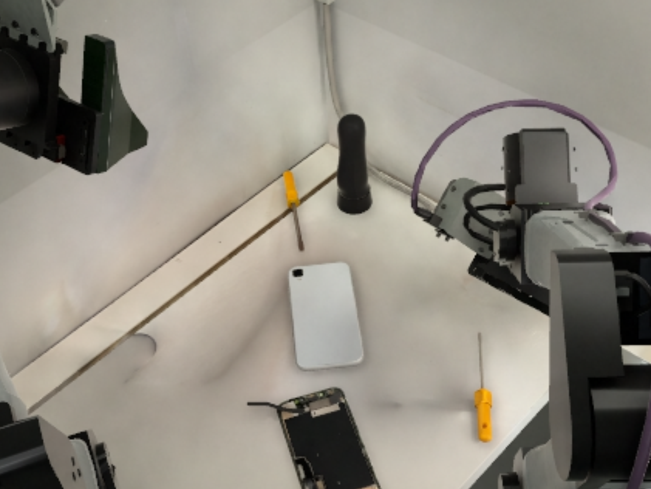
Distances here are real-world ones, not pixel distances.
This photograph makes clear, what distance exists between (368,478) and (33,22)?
1.740 feet

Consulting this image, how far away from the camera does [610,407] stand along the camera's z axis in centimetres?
48.6

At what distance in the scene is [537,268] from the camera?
0.682m

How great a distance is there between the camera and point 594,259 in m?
0.509

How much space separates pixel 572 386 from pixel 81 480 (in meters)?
0.293

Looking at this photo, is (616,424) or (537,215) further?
(537,215)

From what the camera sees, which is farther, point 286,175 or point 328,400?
point 286,175

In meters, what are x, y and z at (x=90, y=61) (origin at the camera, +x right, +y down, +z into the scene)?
(-0.169, -0.132, 0.661)

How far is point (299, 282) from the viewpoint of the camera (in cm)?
108.9

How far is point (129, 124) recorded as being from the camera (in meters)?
0.725

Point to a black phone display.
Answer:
(336, 432)

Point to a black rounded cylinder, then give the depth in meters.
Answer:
(350,138), 1.085 meters

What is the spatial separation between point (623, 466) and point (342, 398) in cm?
51.1

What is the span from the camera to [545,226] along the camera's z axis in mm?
667

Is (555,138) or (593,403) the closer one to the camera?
(593,403)

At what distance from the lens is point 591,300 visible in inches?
19.72

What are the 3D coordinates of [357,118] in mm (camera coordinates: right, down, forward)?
(38, -147, 1083)

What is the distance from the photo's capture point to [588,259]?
51.0 centimetres

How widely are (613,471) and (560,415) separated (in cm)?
3.9
